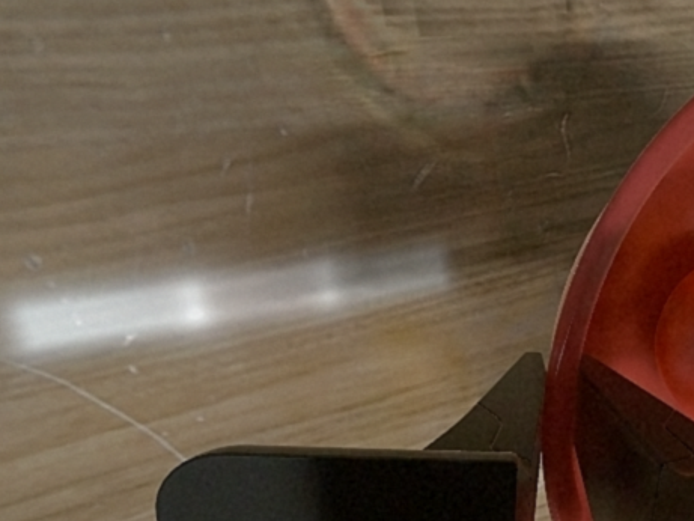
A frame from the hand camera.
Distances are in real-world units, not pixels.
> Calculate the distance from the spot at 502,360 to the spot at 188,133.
Somewhere around 6.3 in.
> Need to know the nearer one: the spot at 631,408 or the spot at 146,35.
It's the spot at 631,408.
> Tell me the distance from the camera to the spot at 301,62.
Its depth is about 7.7 in.
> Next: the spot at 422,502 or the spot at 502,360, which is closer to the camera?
Should be the spot at 422,502.
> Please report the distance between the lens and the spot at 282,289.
Depth: 8.2 in.
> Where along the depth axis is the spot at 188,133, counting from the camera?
7.8 in from the camera.
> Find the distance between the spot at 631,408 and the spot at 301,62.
roughly 6.9 in
